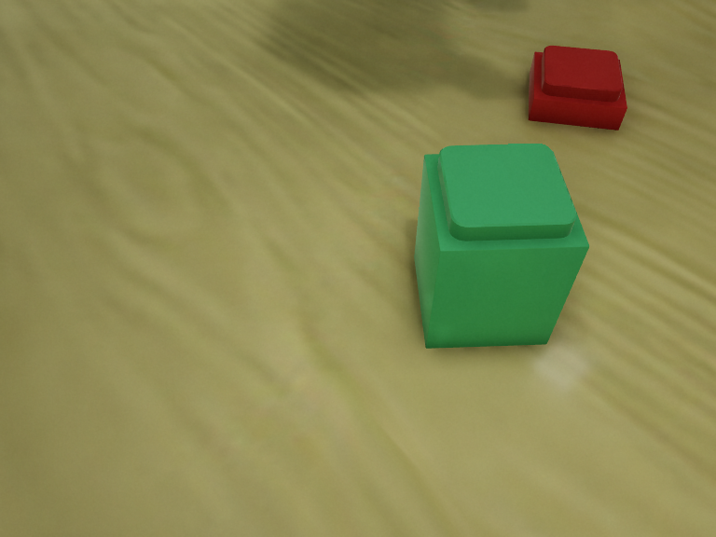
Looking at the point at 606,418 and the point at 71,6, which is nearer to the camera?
the point at 606,418

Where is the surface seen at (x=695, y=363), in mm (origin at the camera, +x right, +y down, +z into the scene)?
(86, 24, 151)

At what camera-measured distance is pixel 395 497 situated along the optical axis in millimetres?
130

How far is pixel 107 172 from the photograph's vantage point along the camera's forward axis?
200mm

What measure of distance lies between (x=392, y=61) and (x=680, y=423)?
171mm

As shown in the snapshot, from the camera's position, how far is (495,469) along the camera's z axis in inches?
5.27

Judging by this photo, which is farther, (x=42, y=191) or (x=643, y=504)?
(x=42, y=191)

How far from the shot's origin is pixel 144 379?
0.489 feet

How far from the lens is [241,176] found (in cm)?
19.8

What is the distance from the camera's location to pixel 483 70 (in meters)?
0.238

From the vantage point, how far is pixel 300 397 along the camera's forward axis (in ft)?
0.478

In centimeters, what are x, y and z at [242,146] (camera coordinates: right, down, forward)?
(-4.1, -4.3, 20.8)

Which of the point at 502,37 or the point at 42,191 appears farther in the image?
the point at 502,37

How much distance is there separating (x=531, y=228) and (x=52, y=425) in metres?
0.120

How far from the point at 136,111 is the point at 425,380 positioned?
0.500 feet

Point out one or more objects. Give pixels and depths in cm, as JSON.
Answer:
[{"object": "red brick", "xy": [555, 71], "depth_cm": 21.2}, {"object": "green brick", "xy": [523, 243], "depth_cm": 12.6}]

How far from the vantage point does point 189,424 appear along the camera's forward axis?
141 mm

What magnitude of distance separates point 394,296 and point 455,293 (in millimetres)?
32
